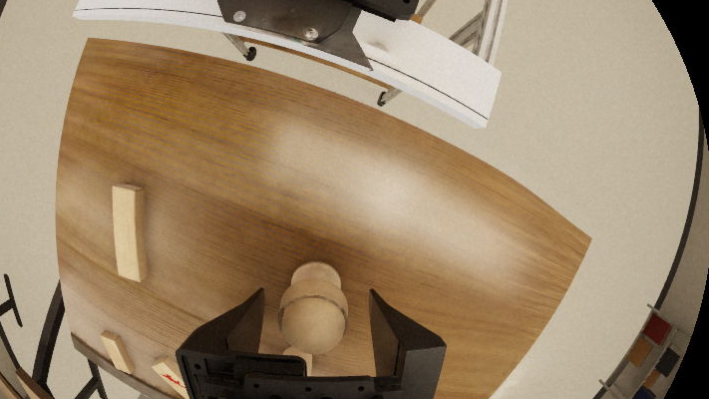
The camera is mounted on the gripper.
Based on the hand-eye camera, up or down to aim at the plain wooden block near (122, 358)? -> down
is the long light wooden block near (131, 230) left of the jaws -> yes
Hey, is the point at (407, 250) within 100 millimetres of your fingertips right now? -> yes
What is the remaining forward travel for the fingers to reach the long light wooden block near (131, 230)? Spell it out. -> seventeen millimetres
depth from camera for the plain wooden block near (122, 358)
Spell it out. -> two hundred thirty-six millimetres
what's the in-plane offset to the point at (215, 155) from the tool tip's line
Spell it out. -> eighty millimetres left / one hundred three millimetres up
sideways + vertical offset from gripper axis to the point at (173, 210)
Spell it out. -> one hundred twenty-six millimetres left / fifty-eight millimetres up
